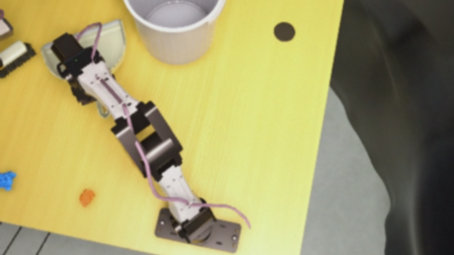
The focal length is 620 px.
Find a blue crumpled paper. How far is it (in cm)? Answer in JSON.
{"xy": [8, 182], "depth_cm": 148.7}
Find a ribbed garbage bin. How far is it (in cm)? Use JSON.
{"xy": [164, 9], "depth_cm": 171.6}
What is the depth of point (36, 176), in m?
1.52
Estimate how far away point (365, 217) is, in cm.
229.0
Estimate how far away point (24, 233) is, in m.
2.18
